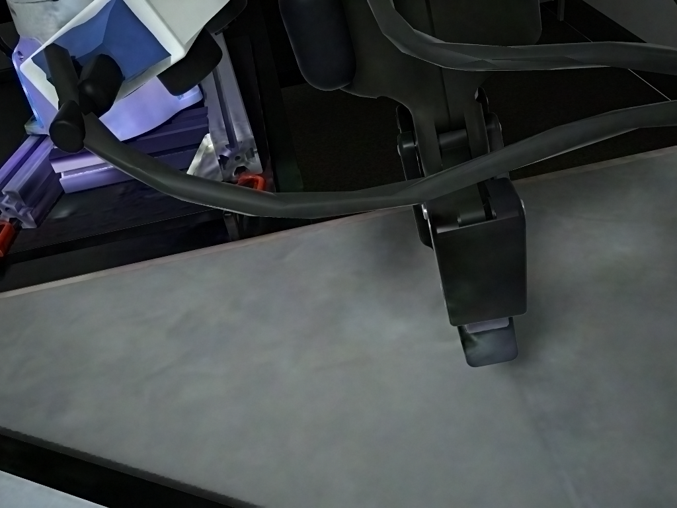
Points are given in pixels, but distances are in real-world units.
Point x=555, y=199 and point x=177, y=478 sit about 356 mm from each other.
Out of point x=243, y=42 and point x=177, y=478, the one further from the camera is point x=243, y=42.
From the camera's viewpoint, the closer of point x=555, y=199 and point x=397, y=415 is point x=397, y=415.
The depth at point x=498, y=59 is 122 mm.
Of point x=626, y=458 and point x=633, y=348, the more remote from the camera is point x=633, y=348.
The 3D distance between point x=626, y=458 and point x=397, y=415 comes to 127 mm.
